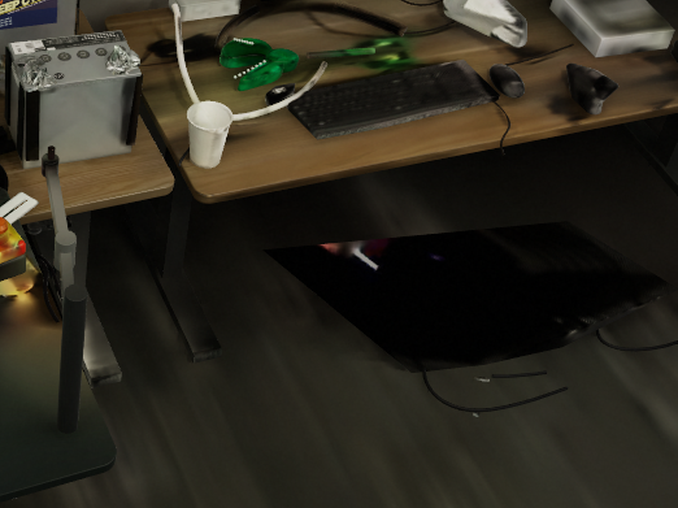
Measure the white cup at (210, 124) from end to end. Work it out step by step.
Physical size: about 13.1 cm
Edge pixels: (210, 101), (210, 167)
Size in pixels = 167 - 101 = 66 px
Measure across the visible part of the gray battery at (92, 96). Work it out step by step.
Physical size: about 27.7 cm
Edge pixels: (5, 107), (141, 91)
Size in pixels = sqrt((141 - 5)^2 + (107 - 91)^2) = 137 px
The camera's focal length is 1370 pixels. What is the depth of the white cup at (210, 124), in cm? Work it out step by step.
Depth = focal length * physical size / size in pixels = 1370 * 13.1 / 66 = 271.9 cm
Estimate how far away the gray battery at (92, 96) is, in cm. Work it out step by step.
Depth = focal length * physical size / size in pixels = 1370 * 27.7 / 137 = 277.0 cm
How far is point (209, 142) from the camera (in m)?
2.653
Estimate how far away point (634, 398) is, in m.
3.197
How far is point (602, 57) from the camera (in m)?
3.170
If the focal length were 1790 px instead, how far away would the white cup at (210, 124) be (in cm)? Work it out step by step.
Depth = focal length * physical size / size in pixels = 1790 * 13.1 / 66 = 355.3 cm
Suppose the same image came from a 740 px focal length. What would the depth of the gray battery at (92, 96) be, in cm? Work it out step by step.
Depth = focal length * physical size / size in pixels = 740 * 27.7 / 137 = 149.6 cm
